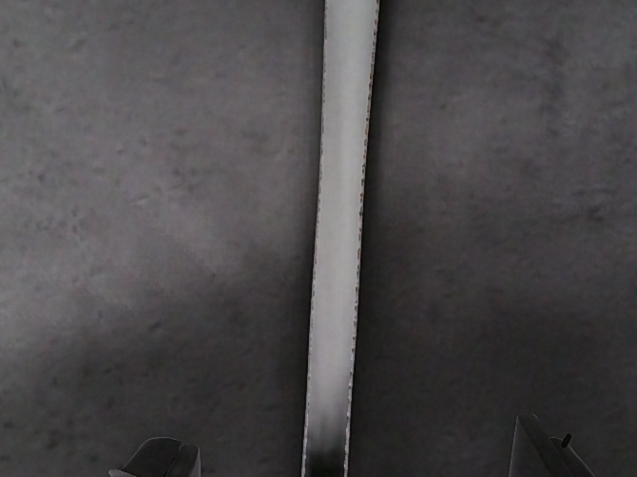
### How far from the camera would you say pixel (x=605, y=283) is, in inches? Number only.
6.2

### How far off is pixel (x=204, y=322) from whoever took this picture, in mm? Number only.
159

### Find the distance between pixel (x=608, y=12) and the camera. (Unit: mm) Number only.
165

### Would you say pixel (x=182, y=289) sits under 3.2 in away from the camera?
no

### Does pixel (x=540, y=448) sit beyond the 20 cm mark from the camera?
no

